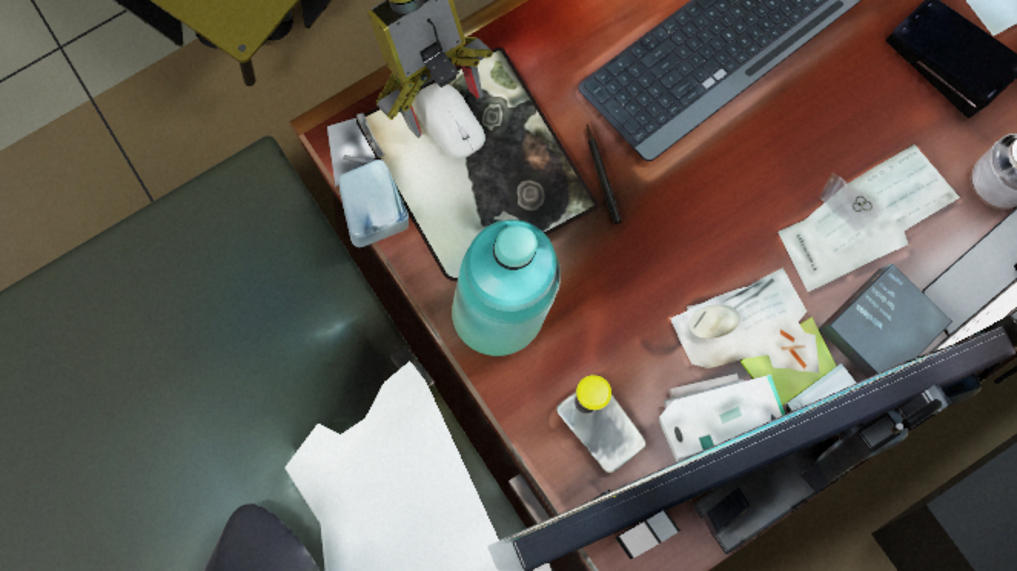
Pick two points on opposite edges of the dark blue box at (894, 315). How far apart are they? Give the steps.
True size ≈ 11.5 cm
Opposite edges: (849, 360), (920, 290)
Size in pixels = √((920 − 849)² + (360 − 290)²) = 100 px
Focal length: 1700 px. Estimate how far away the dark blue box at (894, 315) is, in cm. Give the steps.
Distance = focal length × true size / size in pixels = 1700 × 11.5 / 100 = 195.5 cm
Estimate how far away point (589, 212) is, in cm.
206.8
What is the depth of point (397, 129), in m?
2.12
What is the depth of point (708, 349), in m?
2.00
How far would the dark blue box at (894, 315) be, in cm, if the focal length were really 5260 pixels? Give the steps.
Distance = focal length × true size / size in pixels = 5260 × 11.5 / 100 = 604.9 cm
